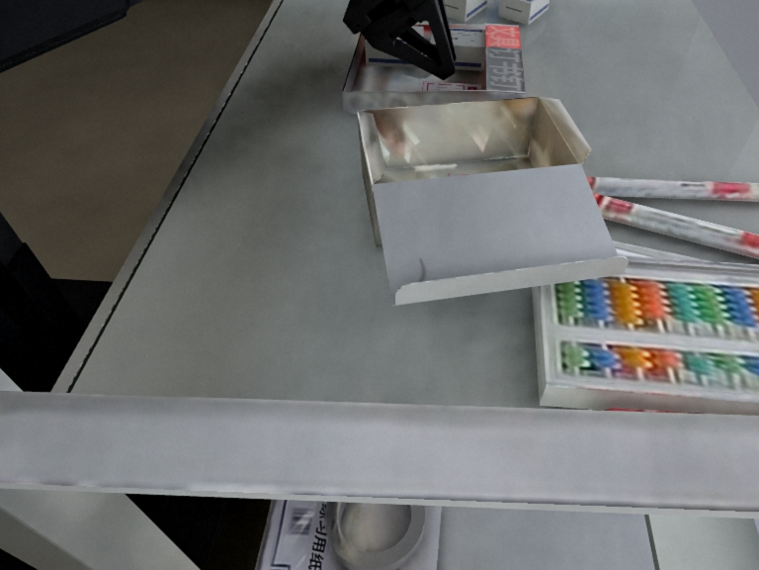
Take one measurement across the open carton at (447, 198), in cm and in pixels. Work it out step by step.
True size ~ 14.2 cm
Edge pixels: (368, 209), (586, 179)
Apparent size = sqrt((586 - 368)**2 + (209 - 179)**2) = 220 px
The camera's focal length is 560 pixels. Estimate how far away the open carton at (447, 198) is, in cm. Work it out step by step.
Depth = focal length * true size / apparent size = 560 * 14.2 / 220 = 36.1 cm
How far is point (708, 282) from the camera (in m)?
0.351
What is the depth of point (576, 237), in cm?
33.9
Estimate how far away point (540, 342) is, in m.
0.323
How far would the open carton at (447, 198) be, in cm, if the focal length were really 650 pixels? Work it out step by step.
Depth = focal length * true size / apparent size = 650 * 14.2 / 220 = 42.0 cm
